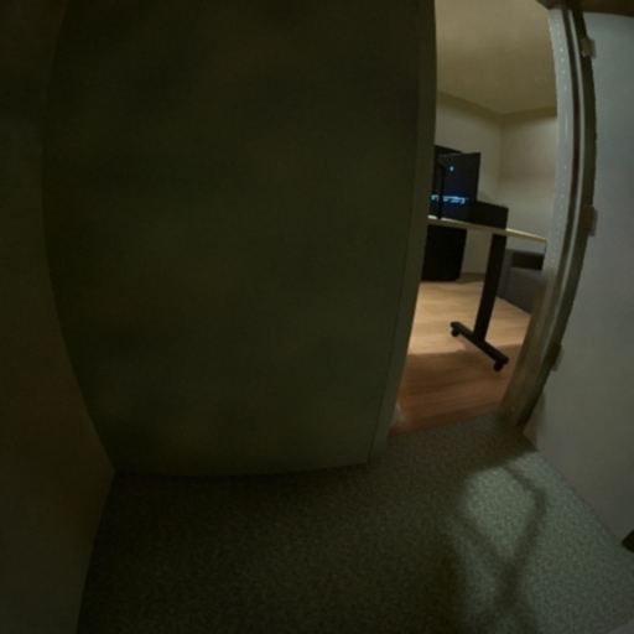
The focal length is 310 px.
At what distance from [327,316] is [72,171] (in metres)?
0.771

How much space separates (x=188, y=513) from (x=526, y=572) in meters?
1.103

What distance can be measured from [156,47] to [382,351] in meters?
1.023

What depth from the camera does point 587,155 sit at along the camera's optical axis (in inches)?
29.77

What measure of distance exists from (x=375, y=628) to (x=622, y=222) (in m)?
1.457

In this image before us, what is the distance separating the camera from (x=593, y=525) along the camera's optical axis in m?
0.630

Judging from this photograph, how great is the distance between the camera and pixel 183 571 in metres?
0.603

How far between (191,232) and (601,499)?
1.645 m

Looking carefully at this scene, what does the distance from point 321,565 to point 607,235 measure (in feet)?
4.724

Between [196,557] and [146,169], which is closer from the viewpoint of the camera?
[146,169]

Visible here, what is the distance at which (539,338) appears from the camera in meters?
1.099

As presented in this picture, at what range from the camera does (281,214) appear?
0.689m

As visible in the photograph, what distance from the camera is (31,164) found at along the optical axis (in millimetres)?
450

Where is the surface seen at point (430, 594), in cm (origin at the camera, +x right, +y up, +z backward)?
(31.4, -77.0, -56.8)

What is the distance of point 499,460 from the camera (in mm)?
1046

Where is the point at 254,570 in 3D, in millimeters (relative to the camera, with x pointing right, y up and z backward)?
(-175, -709, -649)

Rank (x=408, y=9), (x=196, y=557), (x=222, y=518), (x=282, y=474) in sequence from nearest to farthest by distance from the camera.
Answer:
(x=408, y=9), (x=196, y=557), (x=222, y=518), (x=282, y=474)

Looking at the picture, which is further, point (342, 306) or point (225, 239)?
point (342, 306)

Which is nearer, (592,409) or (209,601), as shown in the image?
(209,601)

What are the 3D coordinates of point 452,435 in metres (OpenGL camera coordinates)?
(0.602, -0.525, -1.212)

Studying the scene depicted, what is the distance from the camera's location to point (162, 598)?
50.5 centimetres

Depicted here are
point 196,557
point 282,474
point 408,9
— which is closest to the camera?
point 408,9

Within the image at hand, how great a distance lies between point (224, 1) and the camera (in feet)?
1.441
